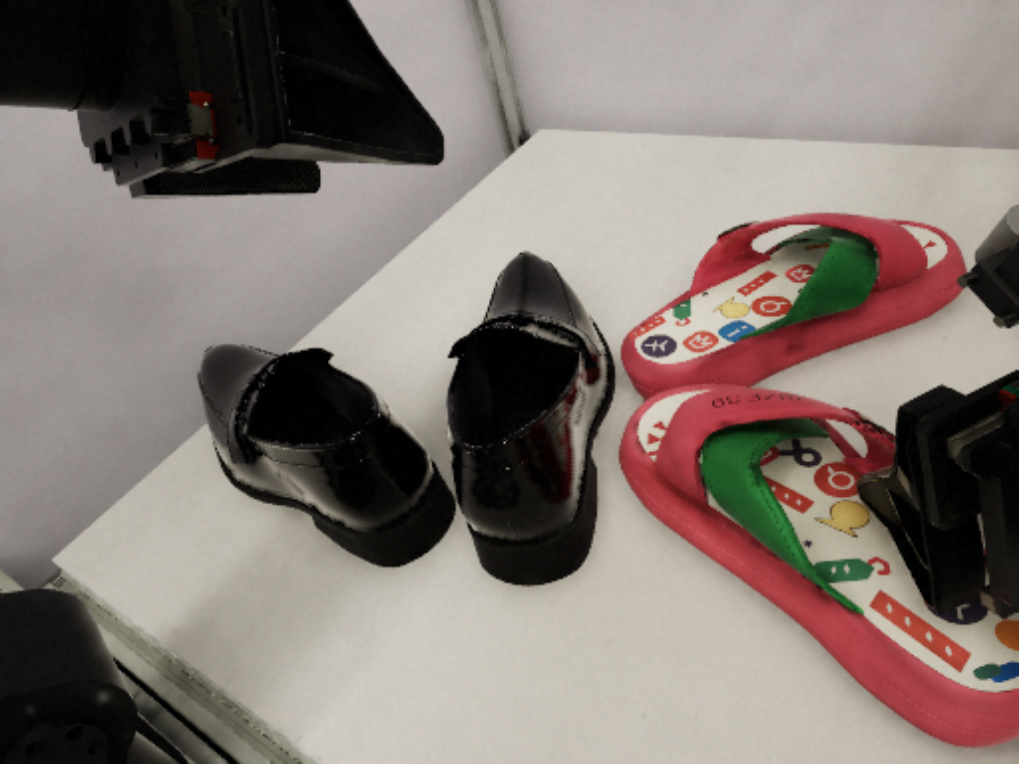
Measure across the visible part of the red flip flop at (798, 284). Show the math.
Actual span ≈ 26.0 cm
Endpoints: (621, 353), (941, 229)
Span in the image = √((941 - 621)² + (353 - 229)²) = 343 px
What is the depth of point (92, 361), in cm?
61.8
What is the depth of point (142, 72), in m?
0.224
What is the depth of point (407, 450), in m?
0.452
